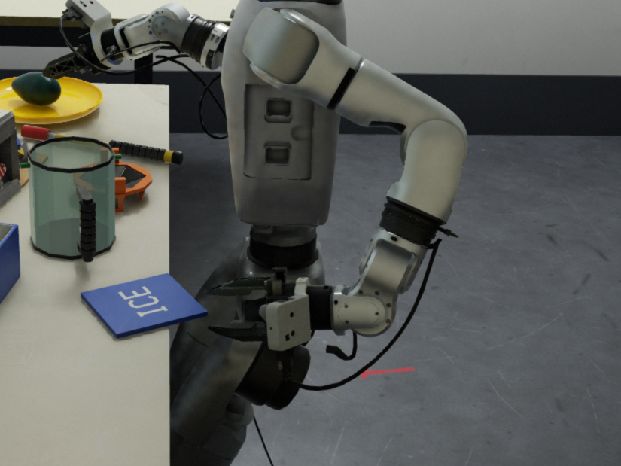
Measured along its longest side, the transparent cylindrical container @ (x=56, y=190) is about 0.16 metres.
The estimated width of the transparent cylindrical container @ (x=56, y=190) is 0.10 metres.
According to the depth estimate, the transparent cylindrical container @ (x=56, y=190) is 1.34 metres from the camera.
